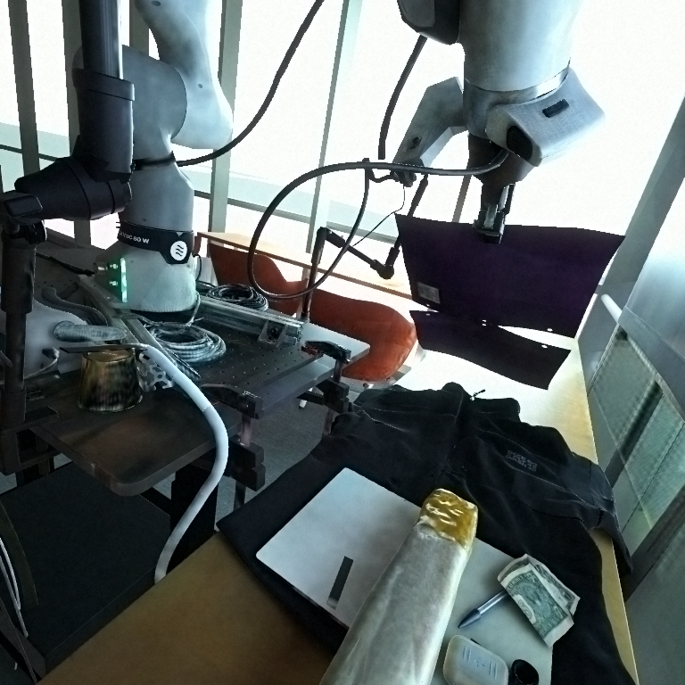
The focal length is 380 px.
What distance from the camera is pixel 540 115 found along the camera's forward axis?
322mm

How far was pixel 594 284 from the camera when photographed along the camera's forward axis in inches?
20.99

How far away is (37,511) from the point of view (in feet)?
3.28

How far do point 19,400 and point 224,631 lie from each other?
0.31 m

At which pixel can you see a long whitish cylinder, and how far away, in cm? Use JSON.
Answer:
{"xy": [388, 639], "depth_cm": 30.7}

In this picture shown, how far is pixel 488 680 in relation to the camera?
32.7cm

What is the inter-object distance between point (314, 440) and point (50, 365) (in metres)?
1.47

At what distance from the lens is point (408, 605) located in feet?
1.10

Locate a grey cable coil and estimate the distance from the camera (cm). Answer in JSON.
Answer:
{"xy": [166, 329], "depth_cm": 68.2}

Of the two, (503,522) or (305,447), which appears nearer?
(503,522)

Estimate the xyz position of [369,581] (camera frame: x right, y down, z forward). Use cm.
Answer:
(3.0, 26.1, 41.6)

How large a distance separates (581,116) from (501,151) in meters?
0.07

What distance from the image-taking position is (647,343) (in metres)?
1.00

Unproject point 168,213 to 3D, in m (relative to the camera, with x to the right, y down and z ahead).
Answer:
(-0.291, -0.215, 0.638)

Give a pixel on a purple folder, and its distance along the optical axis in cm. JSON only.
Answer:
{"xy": [557, 293], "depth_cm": 57.4}

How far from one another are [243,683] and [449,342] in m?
0.68

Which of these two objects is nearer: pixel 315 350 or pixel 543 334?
pixel 315 350

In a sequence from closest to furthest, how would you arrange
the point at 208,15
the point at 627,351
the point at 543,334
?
1. the point at 208,15
2. the point at 627,351
3. the point at 543,334

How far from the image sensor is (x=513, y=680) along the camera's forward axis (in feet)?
1.11

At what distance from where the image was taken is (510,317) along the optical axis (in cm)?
66.0
